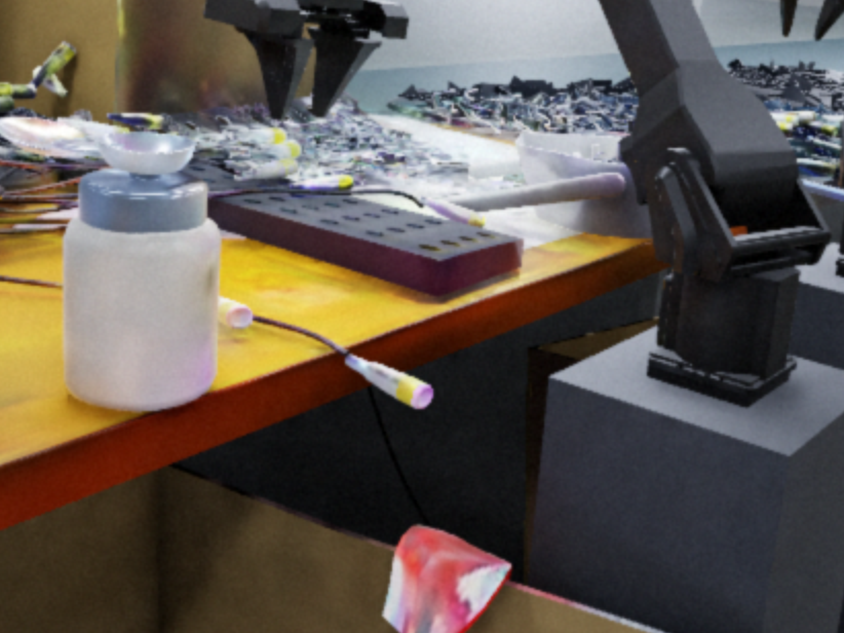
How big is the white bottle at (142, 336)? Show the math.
Physical size ~ 8.2 cm
Endpoints: (142, 234), (142, 410)
Size in pixels = 410 - 234 = 176 px
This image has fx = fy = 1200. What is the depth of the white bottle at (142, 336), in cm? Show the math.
Distance from the camera = focal length * physical size / size in pixels = 1200 * 8.2 / 176 = 55.9 cm
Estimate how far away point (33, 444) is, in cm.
51.1
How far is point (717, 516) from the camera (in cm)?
60.9
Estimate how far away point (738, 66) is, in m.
2.06
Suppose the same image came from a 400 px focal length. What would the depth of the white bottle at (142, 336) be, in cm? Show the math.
Distance from the camera = focal length * physical size / size in pixels = 400 * 8.2 / 176 = 18.6 cm
